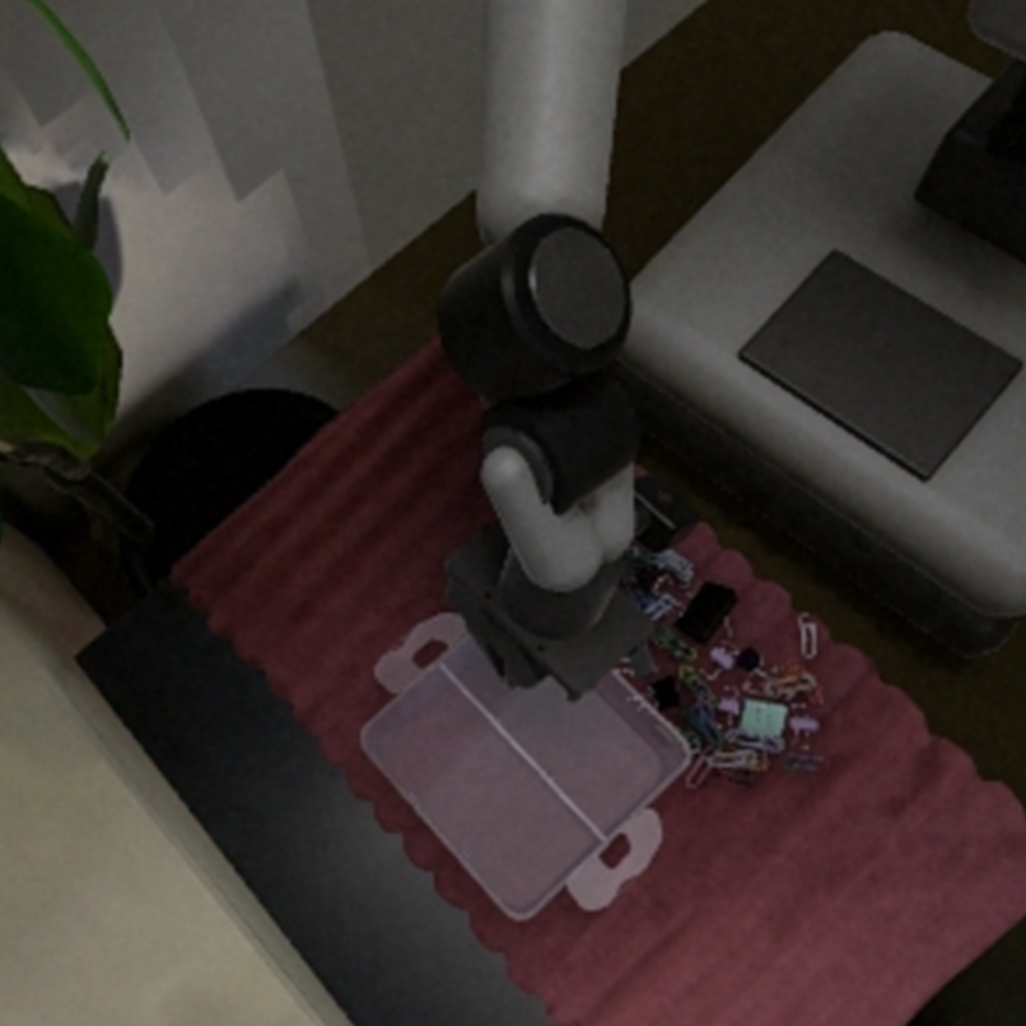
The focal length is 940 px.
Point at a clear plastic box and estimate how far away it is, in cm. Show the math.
Pixel: (583, 782)
Opposite edges: (404, 637), (640, 873)
Span in the image = √((640 − 404)² + (873 − 637)²) = 334 px
Actual span ≈ 19.4 cm
Distance = focal length × actual span ÷ span in the image = 940 × 19.4 ÷ 334 = 54.6 cm
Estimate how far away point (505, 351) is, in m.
0.369
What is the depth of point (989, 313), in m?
0.852
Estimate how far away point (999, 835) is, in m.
0.556
